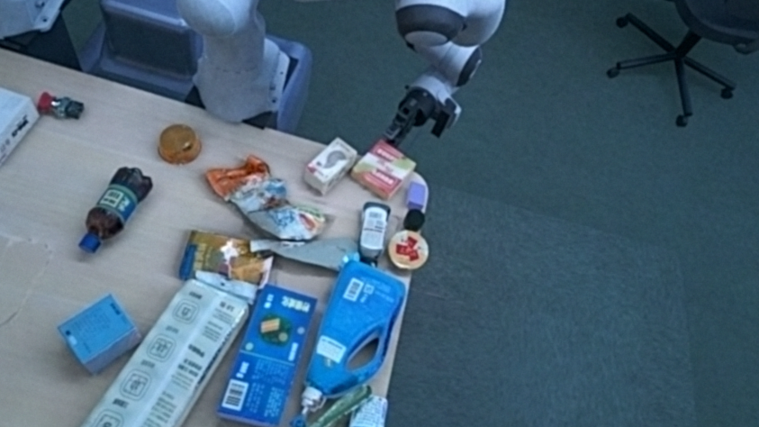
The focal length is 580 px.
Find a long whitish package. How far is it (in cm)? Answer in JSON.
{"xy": [148, 416], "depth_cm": 83.4}
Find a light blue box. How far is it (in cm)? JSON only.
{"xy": [97, 327], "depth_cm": 87.9}
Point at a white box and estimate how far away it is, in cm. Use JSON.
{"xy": [11, 117], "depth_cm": 103.6}
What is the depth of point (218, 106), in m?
1.18
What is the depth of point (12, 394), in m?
0.87
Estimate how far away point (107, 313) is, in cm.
89.2
